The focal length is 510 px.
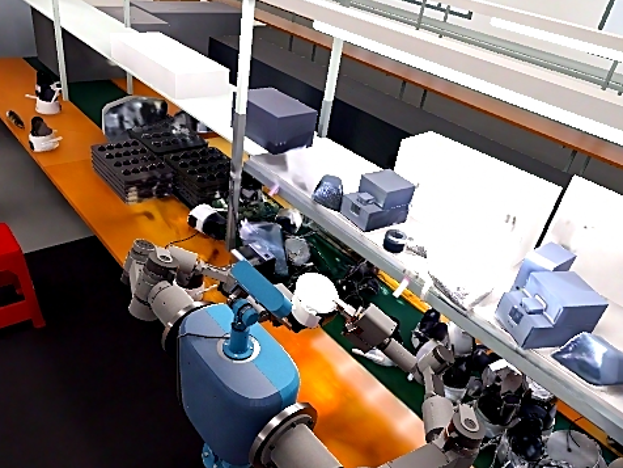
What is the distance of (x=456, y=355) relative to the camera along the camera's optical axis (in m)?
1.73

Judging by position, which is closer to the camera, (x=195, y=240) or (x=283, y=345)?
(x=283, y=345)

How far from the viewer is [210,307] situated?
46.18 inches

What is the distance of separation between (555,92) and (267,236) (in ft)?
4.20

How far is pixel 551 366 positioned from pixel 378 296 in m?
0.89

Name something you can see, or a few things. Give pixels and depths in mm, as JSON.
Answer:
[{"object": "blue-grey stepped box", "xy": [555, 313], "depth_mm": 1182}, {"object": "grey stepped box", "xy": [391, 197], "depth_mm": 1543}]

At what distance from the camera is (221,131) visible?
2059 millimetres

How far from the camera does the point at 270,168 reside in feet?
6.04

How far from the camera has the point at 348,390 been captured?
5.258 ft

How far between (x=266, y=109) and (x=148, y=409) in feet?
4.72

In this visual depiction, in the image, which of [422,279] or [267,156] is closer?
[422,279]

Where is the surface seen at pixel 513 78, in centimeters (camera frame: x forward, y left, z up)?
(94.0, -36.9, 28.5)

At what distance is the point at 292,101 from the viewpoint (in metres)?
2.04

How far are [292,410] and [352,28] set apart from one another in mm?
857

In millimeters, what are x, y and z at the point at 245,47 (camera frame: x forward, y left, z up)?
(1681, 220, 616)

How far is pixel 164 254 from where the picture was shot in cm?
135.7

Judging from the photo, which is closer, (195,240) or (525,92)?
(525,92)

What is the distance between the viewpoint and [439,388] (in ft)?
4.05
